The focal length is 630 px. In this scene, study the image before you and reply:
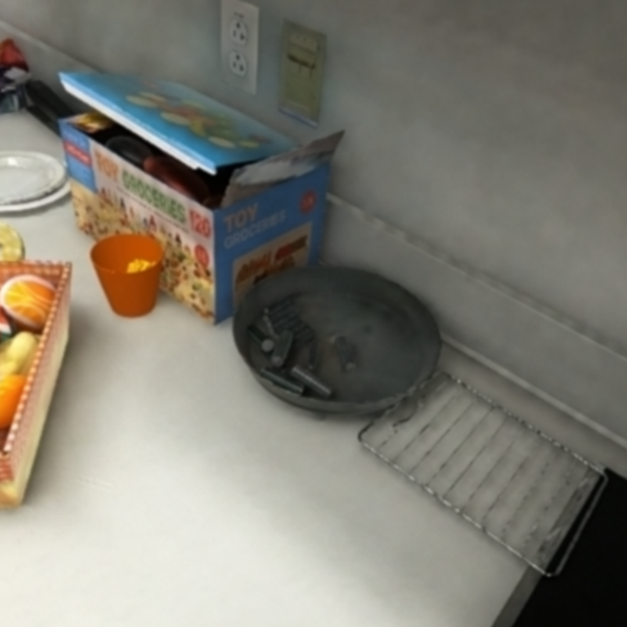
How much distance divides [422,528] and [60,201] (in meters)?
0.705

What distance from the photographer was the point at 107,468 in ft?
1.994

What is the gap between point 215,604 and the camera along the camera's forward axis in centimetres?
51.5

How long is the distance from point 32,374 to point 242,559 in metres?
0.242

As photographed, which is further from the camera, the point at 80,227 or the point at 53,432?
the point at 80,227

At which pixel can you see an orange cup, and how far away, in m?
(123,296), 0.744 m

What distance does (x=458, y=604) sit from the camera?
20.80 inches

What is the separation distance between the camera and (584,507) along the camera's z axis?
1.990 feet

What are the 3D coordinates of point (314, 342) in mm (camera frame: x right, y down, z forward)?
(3, 36, 750)

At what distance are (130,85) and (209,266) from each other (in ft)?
0.875

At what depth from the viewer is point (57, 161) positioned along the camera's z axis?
3.303 ft

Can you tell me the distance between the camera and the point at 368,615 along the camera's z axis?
1.693 feet

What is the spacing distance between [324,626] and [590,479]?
31.7cm

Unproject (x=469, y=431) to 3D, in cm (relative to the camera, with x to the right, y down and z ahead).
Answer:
(17.4, 13.1, 68.1)

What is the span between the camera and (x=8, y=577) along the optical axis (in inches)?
20.49

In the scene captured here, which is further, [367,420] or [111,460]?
[367,420]

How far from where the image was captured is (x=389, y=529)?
58.0 centimetres

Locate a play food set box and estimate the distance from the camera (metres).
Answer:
(267, 183), 0.716 metres

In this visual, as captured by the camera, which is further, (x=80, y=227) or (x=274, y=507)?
(x=80, y=227)
